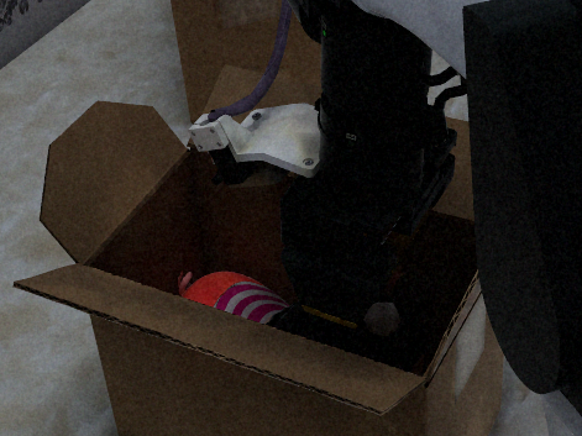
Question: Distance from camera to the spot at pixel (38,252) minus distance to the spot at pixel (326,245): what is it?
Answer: about 0.331 metres

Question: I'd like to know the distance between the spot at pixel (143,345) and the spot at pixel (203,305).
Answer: about 0.073 metres

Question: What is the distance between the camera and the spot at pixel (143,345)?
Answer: about 0.784 metres

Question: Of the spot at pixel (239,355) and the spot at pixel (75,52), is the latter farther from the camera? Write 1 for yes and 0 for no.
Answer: 1

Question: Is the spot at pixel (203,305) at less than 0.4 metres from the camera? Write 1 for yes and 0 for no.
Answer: 0

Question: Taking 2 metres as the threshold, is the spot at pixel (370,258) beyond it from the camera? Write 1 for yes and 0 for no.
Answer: 0

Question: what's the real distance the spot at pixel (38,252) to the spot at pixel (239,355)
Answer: about 0.410 metres

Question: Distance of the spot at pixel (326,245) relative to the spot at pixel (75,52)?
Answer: about 0.624 metres

